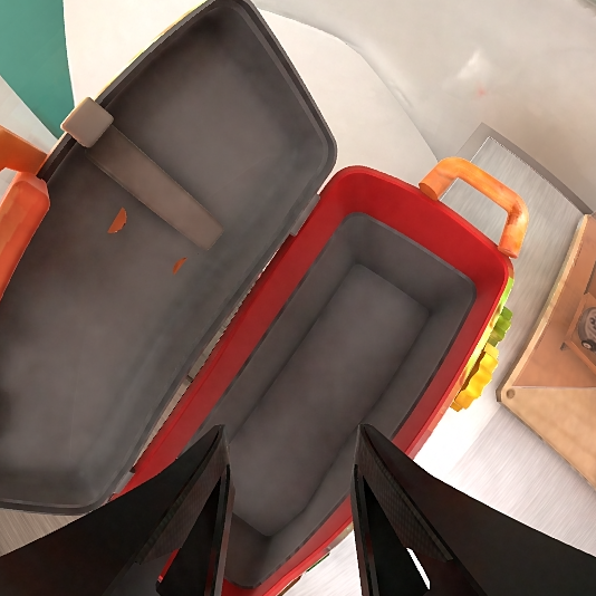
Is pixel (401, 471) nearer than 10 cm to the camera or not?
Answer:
yes
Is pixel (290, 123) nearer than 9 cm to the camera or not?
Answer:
no
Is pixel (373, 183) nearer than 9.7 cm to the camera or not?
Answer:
no
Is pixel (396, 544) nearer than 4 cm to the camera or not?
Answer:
no
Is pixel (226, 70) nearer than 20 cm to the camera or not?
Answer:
yes
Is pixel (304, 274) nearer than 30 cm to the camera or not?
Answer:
yes
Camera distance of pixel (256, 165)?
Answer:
roughly 15.9 cm
